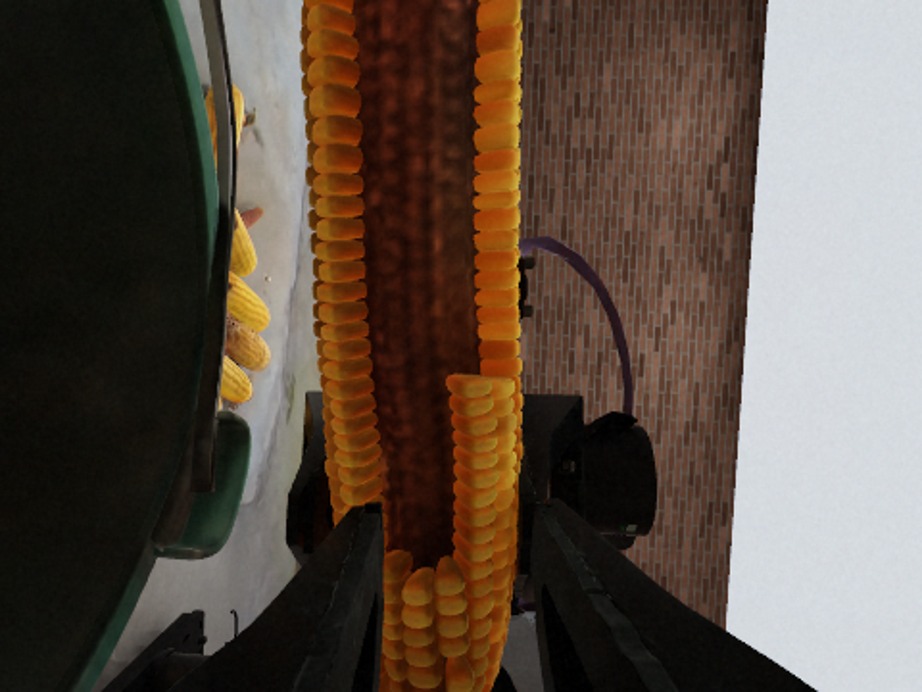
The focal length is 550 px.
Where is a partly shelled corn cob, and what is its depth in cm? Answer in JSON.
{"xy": [425, 100], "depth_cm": 11.0}
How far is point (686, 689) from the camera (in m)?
0.046
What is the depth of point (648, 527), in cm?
26.8
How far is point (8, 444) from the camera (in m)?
0.216
